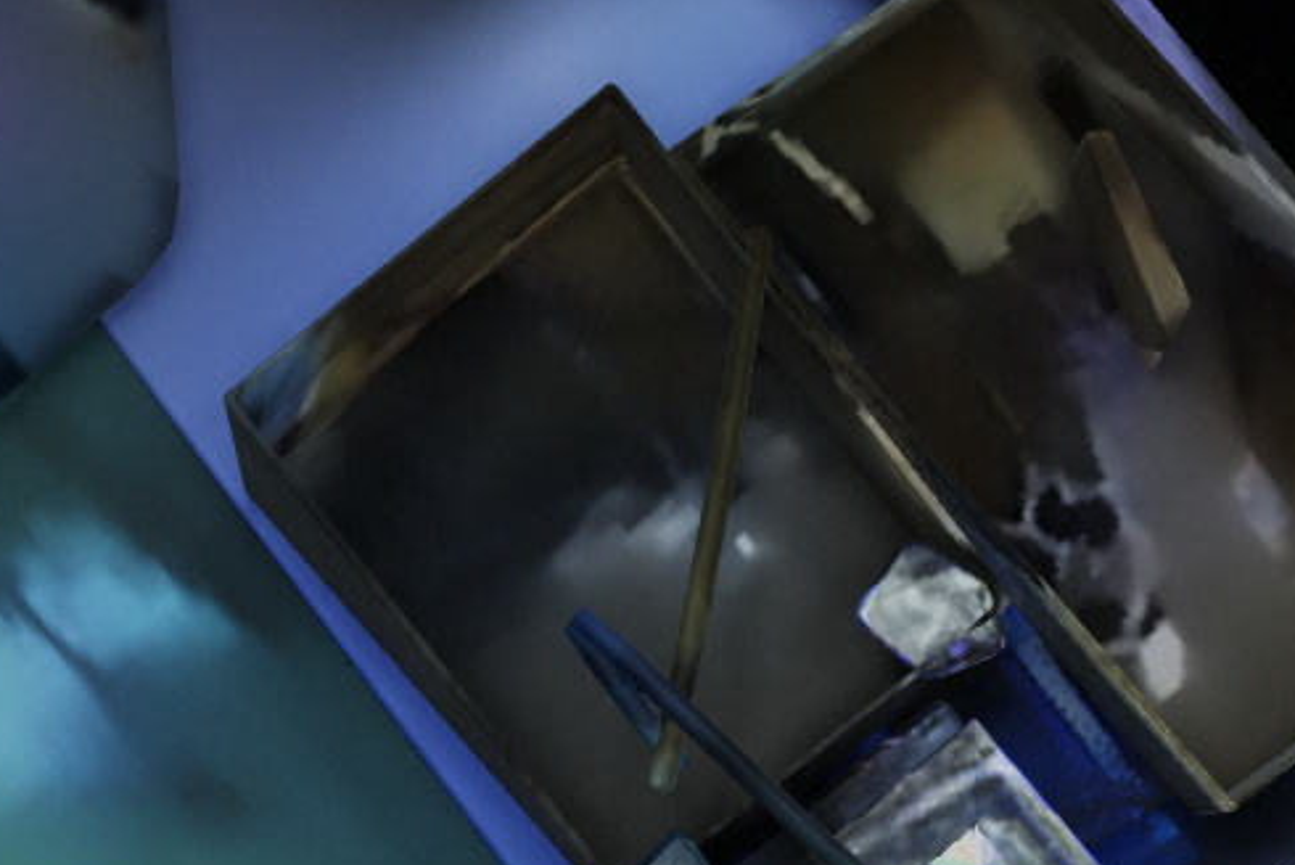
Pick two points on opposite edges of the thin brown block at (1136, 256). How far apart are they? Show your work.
Physical size: about 8.0 cm
Opposite edges: (1086, 132), (1170, 341)
Size in the image = sqrt((1170 - 1086)^2 + (341 - 132)^2) = 225 px
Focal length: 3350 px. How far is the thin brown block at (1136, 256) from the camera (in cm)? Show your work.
Depth = focal length * physical size / size in the image = 3350 * 8.0 / 225 = 119.1 cm
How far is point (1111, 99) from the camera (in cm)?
122.2
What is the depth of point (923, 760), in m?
1.07
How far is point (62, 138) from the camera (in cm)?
118.5
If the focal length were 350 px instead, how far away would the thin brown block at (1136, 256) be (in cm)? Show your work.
Depth = focal length * physical size / size in the image = 350 * 8.0 / 225 = 12.4 cm
